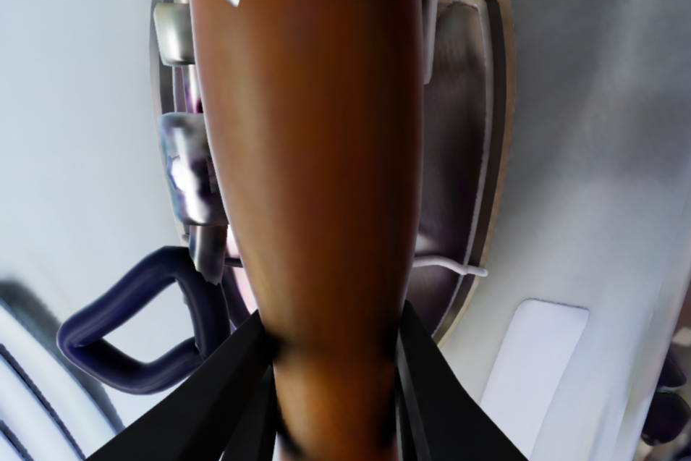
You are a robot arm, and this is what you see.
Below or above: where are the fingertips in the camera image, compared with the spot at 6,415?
In the camera image, the fingertips are above the spot at 6,415.
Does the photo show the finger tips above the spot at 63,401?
Yes.
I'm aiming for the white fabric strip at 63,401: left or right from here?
To grasp the white fabric strip at 63,401, the jaws have to slide left.
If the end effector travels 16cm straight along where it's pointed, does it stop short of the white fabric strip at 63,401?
No
